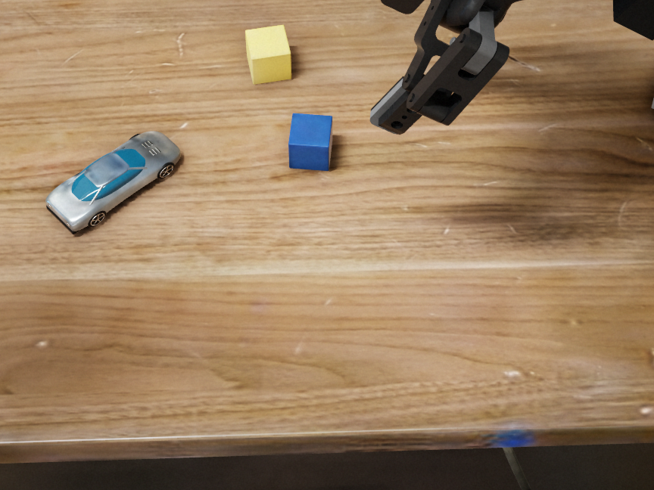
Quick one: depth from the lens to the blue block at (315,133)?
Approximately 94 cm.
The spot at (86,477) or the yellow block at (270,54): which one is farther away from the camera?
Probably the spot at (86,477).
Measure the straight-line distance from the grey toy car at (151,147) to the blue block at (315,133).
roughly 10 cm
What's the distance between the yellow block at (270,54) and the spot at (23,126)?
They're about 17 cm apart.
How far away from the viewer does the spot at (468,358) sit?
Roughly 88 cm.
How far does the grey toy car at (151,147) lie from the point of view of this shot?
The camera is 95 cm from the grey toy car at (151,147).
